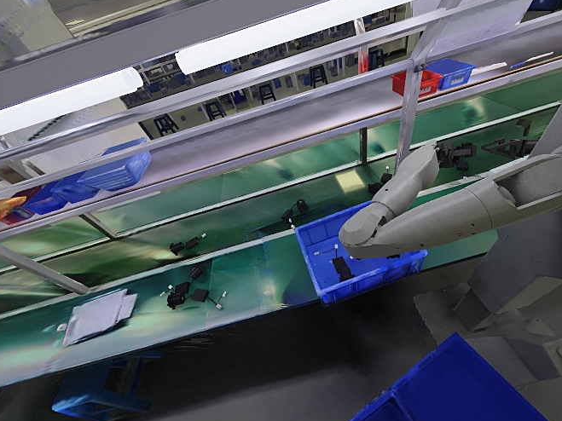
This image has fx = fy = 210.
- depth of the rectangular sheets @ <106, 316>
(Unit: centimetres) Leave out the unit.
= 118.1
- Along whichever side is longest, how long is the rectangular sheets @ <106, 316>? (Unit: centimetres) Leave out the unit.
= 38.6
